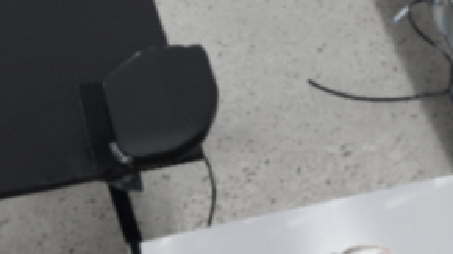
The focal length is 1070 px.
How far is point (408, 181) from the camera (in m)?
2.316
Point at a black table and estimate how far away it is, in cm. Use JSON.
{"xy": [8, 5], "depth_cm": 181.5}
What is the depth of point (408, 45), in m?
2.571
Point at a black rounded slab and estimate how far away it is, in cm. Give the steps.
Pixel: (152, 122)
Opposite edges: (109, 111), (218, 99)
Size in the image = sqrt((218 - 109)**2 + (111 - 99)**2) = 110 px
Actual size ~ 16.3 cm
Depth = focal length * actual size / size in the image = 1070 * 16.3 / 110 = 158.6 cm
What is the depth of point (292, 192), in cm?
232.2
